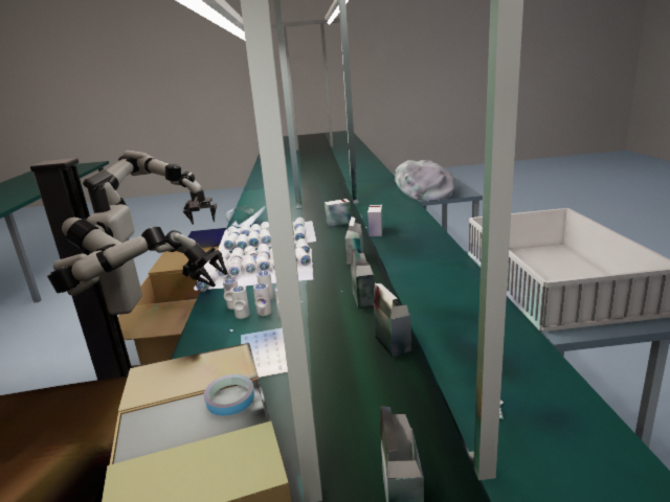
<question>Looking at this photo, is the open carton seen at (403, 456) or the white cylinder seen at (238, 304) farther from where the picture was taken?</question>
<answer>the white cylinder</answer>
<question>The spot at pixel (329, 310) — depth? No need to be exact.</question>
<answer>5 ft</answer>
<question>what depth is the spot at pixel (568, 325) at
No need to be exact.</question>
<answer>4 ft</answer>
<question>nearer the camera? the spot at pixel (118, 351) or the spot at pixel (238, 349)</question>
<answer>the spot at pixel (238, 349)</answer>
